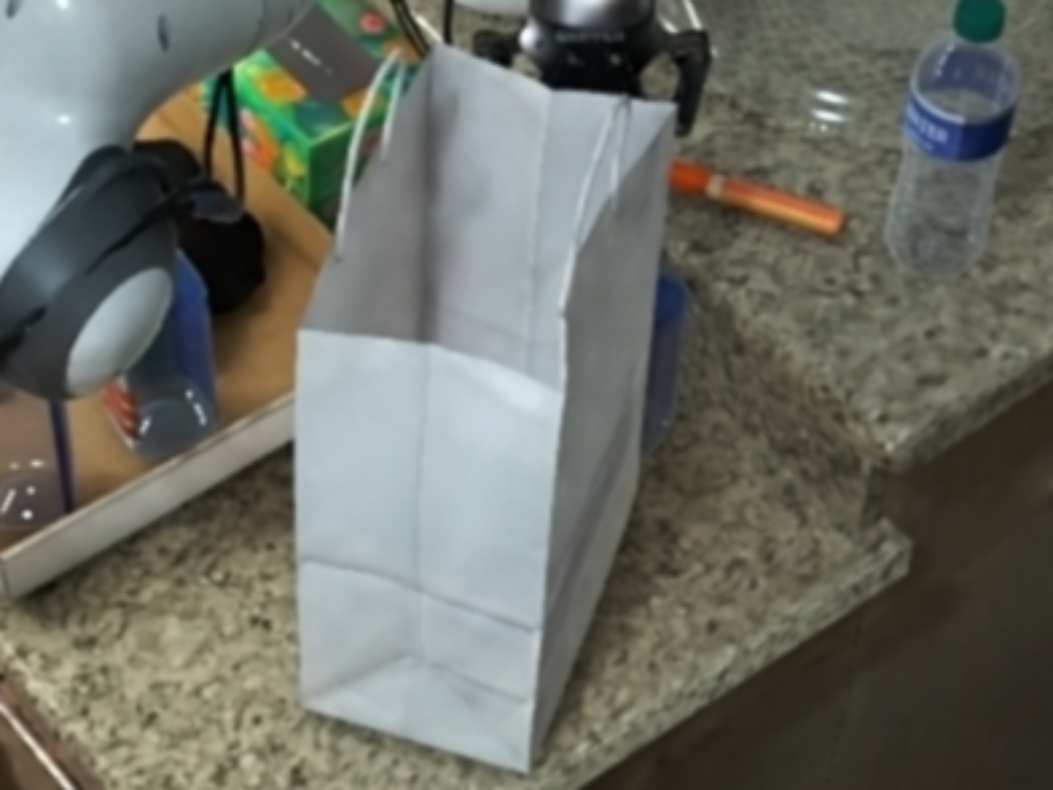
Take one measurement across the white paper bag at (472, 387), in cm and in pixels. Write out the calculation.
Physical size ≈ 39.2 cm
Endpoints: (382, 730), (551, 91)
Size in the image = √((551 − 382)² + (730 − 91)²) = 661 px
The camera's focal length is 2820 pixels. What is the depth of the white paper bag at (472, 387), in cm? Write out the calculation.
Depth = focal length × physical size / size in the image = 2820 × 39.2 / 661 = 167.2 cm
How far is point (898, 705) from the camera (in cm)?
205.0
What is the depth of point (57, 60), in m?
1.235
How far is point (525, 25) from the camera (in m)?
1.646
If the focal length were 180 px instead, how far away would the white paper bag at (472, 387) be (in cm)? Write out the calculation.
Depth = focal length × physical size / size in the image = 180 × 39.2 / 661 = 10.7 cm
